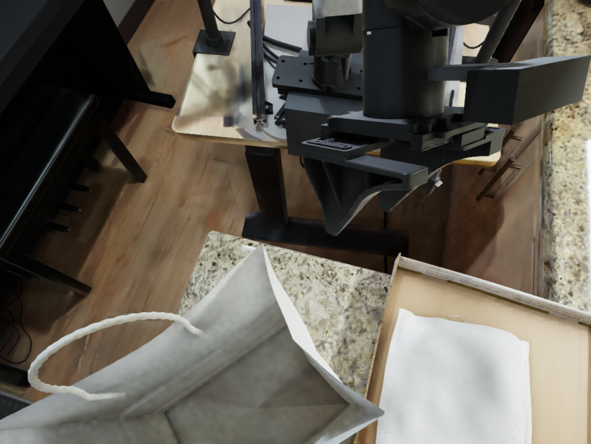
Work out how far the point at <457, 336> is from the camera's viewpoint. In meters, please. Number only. 0.523
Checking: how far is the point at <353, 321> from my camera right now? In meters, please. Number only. 0.591
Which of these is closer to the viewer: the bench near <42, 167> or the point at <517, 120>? point at <517, 120>
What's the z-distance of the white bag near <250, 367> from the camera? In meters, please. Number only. 0.568
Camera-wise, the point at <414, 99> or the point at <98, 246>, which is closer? point at <414, 99>
